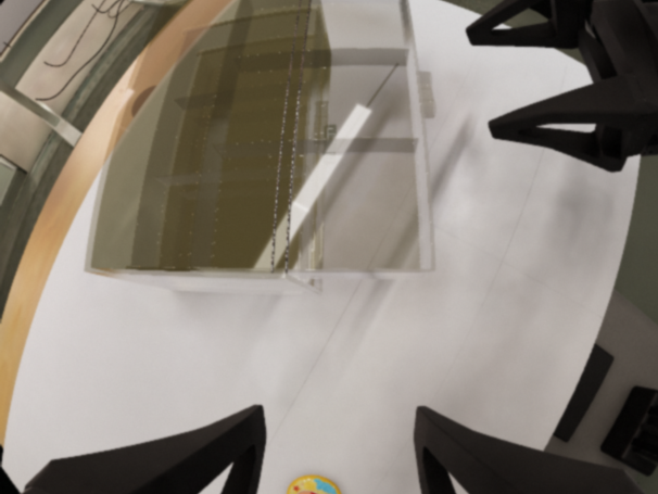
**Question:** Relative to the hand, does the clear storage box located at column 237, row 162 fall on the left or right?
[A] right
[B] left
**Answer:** B

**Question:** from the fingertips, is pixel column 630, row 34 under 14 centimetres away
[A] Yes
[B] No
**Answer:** B

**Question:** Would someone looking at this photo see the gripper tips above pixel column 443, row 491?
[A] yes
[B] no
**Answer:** A

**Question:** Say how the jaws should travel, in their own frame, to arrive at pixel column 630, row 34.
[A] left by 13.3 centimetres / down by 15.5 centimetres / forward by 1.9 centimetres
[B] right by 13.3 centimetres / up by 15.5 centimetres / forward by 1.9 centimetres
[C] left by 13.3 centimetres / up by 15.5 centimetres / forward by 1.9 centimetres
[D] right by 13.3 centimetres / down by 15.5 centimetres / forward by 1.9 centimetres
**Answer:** B

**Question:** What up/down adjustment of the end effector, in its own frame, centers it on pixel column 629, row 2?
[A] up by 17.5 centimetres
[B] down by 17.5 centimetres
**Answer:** A

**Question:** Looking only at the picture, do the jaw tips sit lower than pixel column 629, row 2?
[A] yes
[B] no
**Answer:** A

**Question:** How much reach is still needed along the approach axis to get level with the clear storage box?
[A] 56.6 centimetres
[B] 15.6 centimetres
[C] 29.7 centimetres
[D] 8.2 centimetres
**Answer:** D

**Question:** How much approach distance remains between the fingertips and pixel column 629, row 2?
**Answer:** 2.0 centimetres.

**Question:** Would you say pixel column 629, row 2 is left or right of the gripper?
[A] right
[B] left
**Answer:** A

